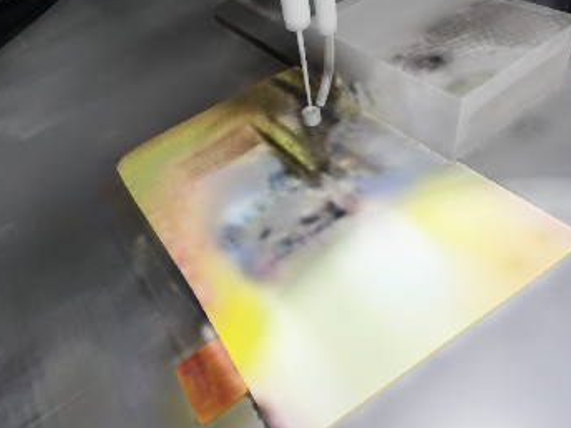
<question>From the yellow plate at (283,241), how far is pixel (405,150)?
A) 10.4 cm
B) 7.4 cm
C) 5.2 cm
D) 3.7 cm</question>
<answer>C)</answer>
<question>For this photo, is pixel (346,332) or pixel (0,7) closer to the camera?
A) pixel (0,7)
B) pixel (346,332)</question>
<answer>B)</answer>
<question>Between pixel (233,360) and pixel (485,186), which is at greater depth?
A) pixel (485,186)
B) pixel (233,360)</question>
<answer>A)</answer>
<question>Depth of the yellow plate at (283,241) from the viewer?
A) 7.0 cm
B) 13.0 cm
C) 2.0 cm
D) 3.7 cm</question>
<answer>B)</answer>
<question>Any idea how far pixel (233,360) is from pixel (0,7)?
A) 43.6 cm
B) 30.6 cm</question>
<answer>B)</answer>
<question>Which is closer to the camera if you compare pixel (508,238) and pixel (382,178)?
A) pixel (382,178)
B) pixel (508,238)</question>
<answer>B)</answer>
